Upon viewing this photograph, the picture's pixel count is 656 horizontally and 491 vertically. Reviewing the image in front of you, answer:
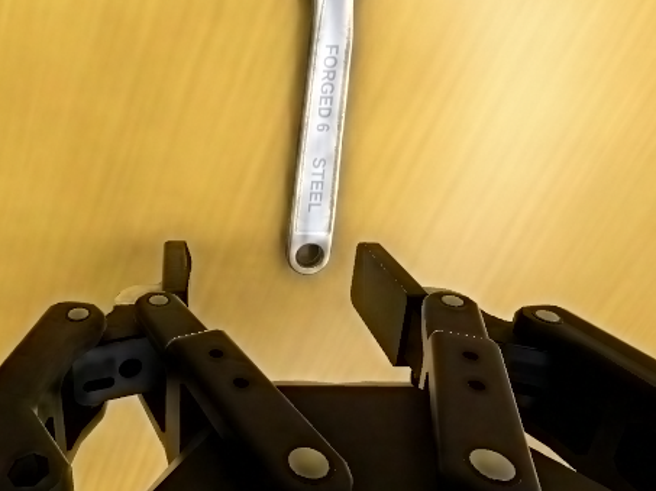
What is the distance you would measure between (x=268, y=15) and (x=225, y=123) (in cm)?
3.8

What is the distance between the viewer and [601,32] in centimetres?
20.2

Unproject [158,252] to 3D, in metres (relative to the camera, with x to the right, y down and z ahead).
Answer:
(-0.067, 0.003, 0.186)

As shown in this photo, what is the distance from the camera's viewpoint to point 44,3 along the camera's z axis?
0.141 m

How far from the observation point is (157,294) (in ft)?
0.385

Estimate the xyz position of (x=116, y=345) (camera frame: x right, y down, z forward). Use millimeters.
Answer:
(-48, 22, 106)

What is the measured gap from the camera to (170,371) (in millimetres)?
98

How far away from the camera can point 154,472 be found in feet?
0.740

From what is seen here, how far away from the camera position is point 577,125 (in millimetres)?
214

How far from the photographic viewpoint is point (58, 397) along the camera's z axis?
0.089 metres

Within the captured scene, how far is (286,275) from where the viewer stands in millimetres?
205

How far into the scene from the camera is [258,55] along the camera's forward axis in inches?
6.68

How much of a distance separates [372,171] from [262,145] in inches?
1.64

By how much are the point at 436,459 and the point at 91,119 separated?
0.142 meters

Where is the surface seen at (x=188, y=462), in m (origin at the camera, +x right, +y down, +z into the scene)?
(-0.023, 0.033, 0.079)
